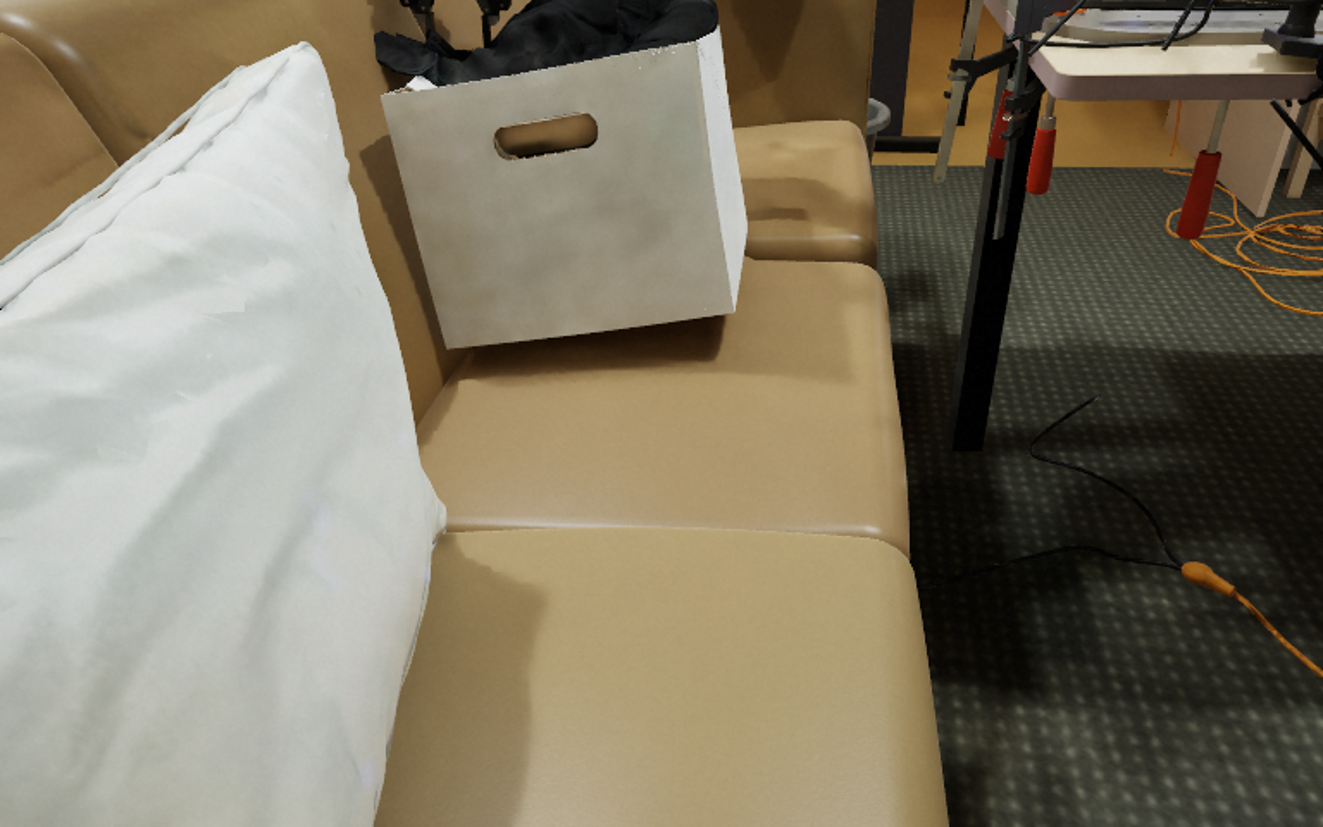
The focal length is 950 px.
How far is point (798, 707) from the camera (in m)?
0.603
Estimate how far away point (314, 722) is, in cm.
43.8
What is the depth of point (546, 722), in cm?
60.4
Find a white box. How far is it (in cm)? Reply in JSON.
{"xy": [645, 250], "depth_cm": 95.8}
